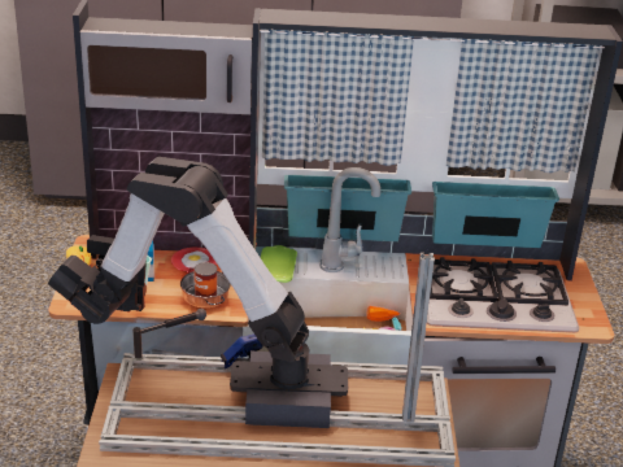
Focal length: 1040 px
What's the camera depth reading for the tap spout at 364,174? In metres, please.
Approximately 2.0m.
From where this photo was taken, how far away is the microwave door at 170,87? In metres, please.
It's about 2.0m away.
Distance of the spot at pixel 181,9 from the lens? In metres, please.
The camera is 3.0m from the spot at pixel 181,9.
